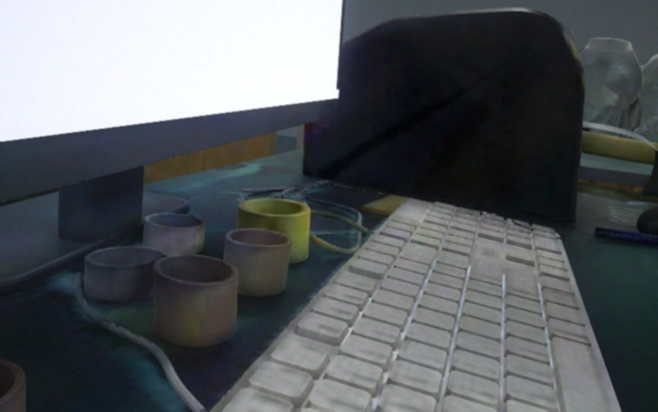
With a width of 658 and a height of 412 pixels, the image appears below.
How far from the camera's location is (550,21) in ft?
1.76

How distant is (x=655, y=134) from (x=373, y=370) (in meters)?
1.00

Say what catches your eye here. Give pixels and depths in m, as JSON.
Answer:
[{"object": "tape core", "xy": [130, 274], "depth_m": 0.288}, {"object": "blue pen", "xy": [654, 239], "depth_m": 0.518}]

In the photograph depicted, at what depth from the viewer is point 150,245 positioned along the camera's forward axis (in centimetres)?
36.1

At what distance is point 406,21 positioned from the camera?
1.927 ft

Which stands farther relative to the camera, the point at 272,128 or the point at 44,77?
the point at 272,128

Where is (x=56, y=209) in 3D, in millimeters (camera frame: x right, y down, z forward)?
(-171, 2, 401)

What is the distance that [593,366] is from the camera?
0.24 m

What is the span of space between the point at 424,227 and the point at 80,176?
0.25 meters

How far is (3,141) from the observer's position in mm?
171

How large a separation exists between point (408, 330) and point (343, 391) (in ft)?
0.20

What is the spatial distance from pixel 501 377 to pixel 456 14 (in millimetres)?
414

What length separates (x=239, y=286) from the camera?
1.025 feet

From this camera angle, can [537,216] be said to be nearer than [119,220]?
No

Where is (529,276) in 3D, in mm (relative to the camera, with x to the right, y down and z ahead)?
(109, 38, 347)

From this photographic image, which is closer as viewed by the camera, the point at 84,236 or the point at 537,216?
the point at 84,236

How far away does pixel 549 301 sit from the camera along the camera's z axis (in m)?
0.31

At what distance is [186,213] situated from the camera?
1.475 ft
